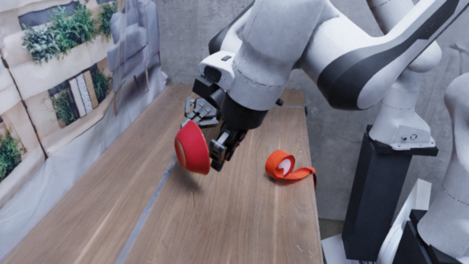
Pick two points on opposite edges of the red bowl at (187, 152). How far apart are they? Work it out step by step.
Actual span ≈ 14.0 cm
Edge pixels: (184, 125), (198, 173)
Apparent span = √((198 − 184)² + (173 − 125)²) = 50 px
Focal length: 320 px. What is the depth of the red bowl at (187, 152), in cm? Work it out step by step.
Depth = focal length × actual span ÷ apparent span = 320 × 14.0 ÷ 50 = 89.6 cm
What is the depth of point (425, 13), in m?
0.389
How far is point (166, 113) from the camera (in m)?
1.441
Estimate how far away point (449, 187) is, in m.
0.695
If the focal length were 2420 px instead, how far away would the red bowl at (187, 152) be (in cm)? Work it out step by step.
Depth = focal length × actual span ÷ apparent span = 2420 × 14.0 ÷ 50 = 677.6 cm
